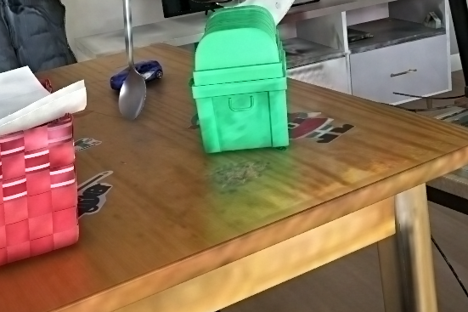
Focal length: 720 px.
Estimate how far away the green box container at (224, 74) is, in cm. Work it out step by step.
True size: about 8.1 cm
Edges: (188, 82), (286, 74)
Apparent size = sqrt((286 - 188)^2 + (82 - 74)^2) = 98 px
Distance from the camera = focal length * true size / apparent size = 720 * 8.1 / 98 = 59.5 cm
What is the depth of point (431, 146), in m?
0.557
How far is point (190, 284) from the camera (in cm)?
50.2
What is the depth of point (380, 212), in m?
0.582
